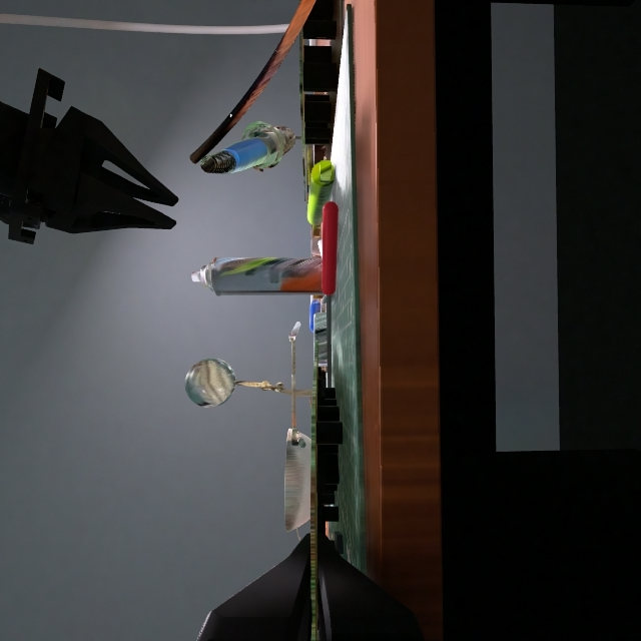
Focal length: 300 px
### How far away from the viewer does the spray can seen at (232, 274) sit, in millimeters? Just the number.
351

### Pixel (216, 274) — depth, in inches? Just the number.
13.8

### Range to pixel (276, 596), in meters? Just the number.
0.075

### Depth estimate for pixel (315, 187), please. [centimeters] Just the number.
21.3

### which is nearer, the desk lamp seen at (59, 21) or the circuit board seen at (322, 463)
circuit board

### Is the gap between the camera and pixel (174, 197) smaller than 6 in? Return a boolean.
false

